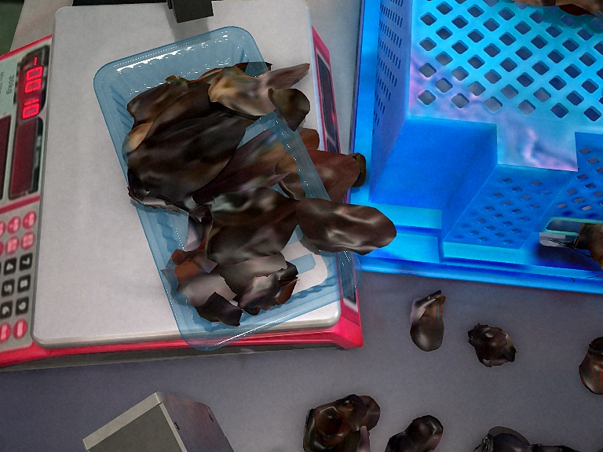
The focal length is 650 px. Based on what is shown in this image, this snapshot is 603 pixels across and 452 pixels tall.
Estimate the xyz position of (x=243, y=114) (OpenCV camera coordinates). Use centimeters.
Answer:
(-4.6, -8.9, 51.6)

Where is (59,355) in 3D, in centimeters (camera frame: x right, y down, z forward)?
(-17.9, 9.6, 48.1)

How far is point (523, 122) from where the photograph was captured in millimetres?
467

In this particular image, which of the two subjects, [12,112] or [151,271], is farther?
[12,112]

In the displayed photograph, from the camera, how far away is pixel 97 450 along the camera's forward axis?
1.020 ft

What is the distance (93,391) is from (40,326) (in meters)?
0.112

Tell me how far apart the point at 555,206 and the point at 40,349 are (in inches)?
16.68

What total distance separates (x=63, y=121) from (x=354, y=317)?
0.283 m

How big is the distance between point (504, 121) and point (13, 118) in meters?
0.419

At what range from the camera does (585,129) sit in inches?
18.39

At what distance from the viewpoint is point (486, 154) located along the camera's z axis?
0.480 m

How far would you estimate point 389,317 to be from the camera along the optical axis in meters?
0.579

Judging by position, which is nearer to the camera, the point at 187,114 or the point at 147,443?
the point at 147,443

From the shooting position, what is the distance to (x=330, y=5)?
2.338 feet

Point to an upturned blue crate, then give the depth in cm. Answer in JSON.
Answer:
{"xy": [426, 199], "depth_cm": 57.0}

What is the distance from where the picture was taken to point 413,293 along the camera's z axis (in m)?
0.588

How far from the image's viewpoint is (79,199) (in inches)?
19.57

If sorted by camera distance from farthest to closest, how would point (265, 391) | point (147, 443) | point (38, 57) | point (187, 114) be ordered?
point (38, 57), point (265, 391), point (187, 114), point (147, 443)
